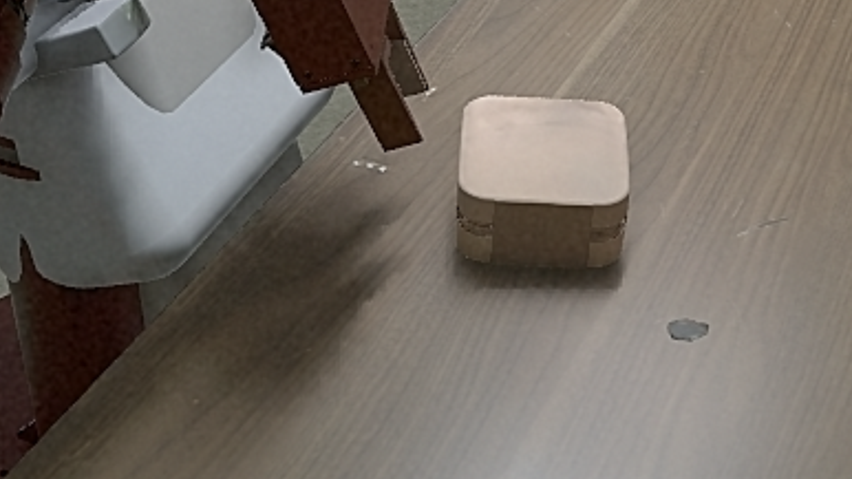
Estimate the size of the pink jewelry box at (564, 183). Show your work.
Real size ~ 9.8 cm
Opposite edges: (457, 178), (628, 186)
Size in the image = sqrt((628 - 457)**2 + (186 - 178)**2) = 171 px
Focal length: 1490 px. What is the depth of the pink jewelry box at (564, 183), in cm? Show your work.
Distance = focal length * real size / size in the image = 1490 * 9.8 / 171 = 85.4 cm
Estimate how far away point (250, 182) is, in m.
1.286
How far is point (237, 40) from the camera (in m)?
1.286
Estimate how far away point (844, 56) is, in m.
1.060
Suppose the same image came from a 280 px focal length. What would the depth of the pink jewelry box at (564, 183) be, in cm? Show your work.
Distance = focal length * real size / size in the image = 280 * 9.8 / 171 = 16.0 cm
